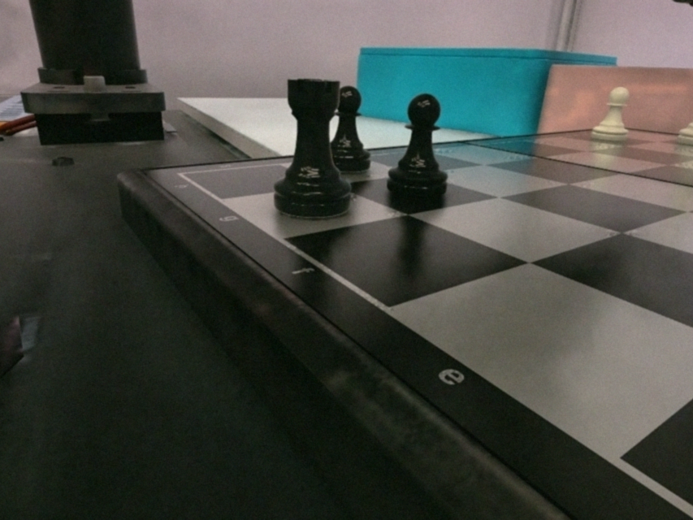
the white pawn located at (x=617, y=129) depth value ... 23 cm
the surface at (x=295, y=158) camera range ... 10 cm
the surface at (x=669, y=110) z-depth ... 28 cm
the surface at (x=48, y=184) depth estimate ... 18 cm
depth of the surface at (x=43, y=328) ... 8 cm
